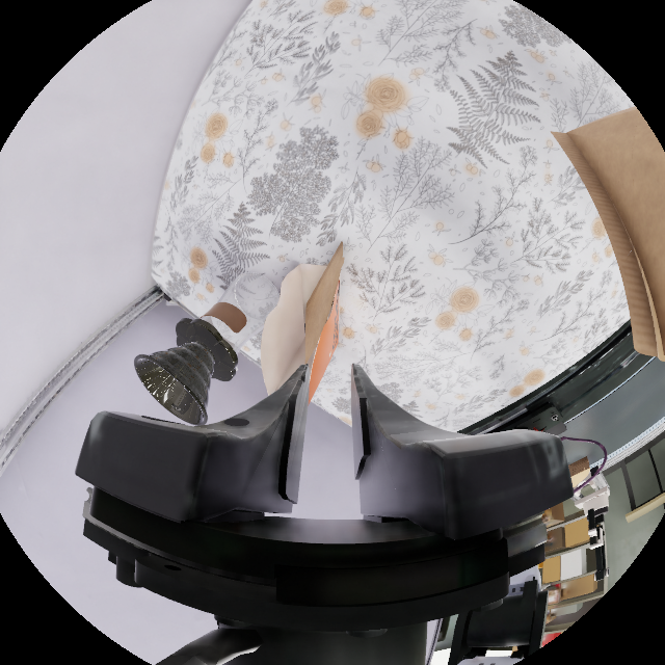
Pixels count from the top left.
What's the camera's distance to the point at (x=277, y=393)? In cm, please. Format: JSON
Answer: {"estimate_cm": 9.9}
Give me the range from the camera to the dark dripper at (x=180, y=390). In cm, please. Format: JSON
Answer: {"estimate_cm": 28.1}
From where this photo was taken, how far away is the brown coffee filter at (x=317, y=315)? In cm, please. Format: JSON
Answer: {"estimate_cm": 30.5}
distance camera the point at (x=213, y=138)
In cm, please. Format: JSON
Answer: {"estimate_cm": 25.9}
